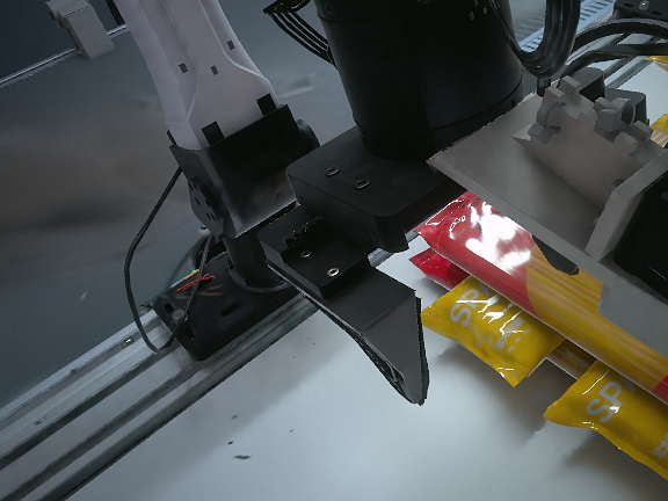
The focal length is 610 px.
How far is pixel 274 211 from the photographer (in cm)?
42.0

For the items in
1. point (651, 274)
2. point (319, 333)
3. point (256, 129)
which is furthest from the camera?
point (319, 333)

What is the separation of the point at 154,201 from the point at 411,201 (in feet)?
1.655

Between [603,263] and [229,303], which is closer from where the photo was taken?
[603,263]

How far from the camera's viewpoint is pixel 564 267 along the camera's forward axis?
0.912 ft

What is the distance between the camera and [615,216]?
0.469 ft

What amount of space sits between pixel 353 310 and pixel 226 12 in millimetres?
861

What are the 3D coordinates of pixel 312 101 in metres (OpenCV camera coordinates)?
(-0.025, -0.174, 0.720)

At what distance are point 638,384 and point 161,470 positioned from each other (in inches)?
12.06

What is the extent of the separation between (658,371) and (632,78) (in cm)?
41.9

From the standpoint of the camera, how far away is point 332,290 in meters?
0.199

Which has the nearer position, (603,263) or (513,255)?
(603,263)

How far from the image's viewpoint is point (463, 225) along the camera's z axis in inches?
16.78

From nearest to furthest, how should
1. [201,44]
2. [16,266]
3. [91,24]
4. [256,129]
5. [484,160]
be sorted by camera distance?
[484,160], [201,44], [256,129], [16,266], [91,24]

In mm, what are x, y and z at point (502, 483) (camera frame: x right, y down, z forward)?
(102, 141, 368)

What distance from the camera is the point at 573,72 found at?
0.164 meters

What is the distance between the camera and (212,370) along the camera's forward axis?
46.8cm

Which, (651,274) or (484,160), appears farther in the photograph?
(484,160)

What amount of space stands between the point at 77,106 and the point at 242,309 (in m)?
0.485

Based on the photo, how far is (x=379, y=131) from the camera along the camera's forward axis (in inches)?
7.71

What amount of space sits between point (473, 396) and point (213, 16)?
11.50 inches

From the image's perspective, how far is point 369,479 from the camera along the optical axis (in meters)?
0.386

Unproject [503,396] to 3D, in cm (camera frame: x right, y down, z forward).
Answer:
(11.4, 9.8, 40.8)
